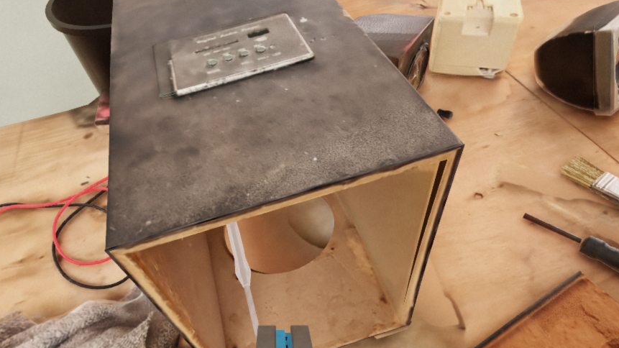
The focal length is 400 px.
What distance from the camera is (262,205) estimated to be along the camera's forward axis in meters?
0.158

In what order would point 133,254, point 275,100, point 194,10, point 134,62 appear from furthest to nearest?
point 194,10 → point 134,62 → point 275,100 → point 133,254

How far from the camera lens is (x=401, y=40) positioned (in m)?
0.468

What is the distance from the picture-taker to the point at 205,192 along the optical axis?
0.162 meters

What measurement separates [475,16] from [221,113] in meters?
0.436

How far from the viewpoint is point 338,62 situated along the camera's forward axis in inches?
8.43

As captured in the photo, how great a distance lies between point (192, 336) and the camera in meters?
0.226

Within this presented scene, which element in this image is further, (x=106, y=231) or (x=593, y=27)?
(x=593, y=27)

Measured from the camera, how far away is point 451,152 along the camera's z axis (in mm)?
172

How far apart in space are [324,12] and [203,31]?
0.256 feet

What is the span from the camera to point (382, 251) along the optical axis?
1.031 ft

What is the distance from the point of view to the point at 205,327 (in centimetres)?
25.8

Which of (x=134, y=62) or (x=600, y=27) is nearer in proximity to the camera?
(x=134, y=62)

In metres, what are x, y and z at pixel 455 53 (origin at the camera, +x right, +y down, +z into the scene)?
(0.193, -0.163, 0.550)

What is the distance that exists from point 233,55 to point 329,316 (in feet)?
0.711

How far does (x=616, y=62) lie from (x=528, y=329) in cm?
35.3

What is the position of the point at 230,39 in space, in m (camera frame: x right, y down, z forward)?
(-0.048, -0.082, 0.233)
